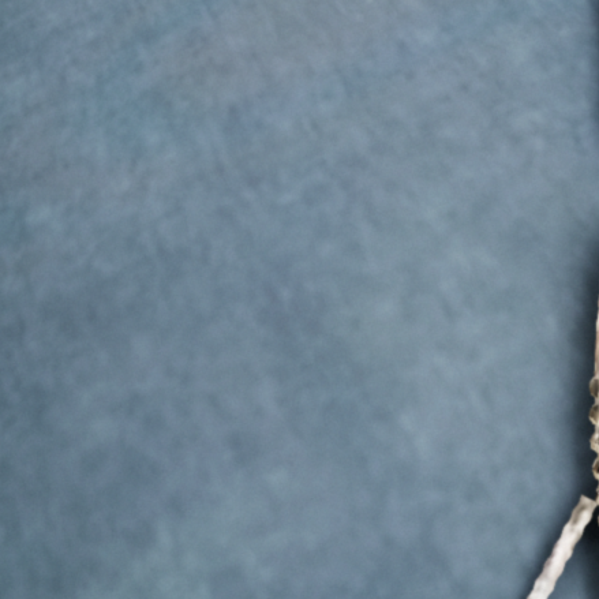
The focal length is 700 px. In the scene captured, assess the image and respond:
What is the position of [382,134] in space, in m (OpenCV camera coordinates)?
(0.031, -0.064, 0.263)

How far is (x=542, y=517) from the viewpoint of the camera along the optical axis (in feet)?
0.741

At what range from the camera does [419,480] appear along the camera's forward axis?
0.765 feet

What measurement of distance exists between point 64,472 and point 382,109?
184 millimetres

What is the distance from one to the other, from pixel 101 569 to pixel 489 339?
165mm

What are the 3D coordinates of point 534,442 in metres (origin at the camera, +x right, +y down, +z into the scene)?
(0.083, 0.050, 0.232)

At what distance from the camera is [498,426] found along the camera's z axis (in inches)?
9.24

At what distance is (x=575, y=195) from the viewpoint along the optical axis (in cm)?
25.1

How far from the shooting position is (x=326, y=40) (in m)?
0.275

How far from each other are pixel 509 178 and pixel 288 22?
0.113 m

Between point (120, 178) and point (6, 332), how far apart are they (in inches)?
2.98

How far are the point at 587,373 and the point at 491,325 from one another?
40mm

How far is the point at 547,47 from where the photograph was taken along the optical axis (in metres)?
0.267

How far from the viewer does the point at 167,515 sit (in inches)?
9.40

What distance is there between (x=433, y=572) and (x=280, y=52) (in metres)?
0.210

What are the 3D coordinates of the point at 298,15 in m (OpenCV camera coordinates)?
(-0.002, -0.120, 0.279)

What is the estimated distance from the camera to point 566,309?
0.793 feet

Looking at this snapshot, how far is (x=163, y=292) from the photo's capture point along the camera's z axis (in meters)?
0.257
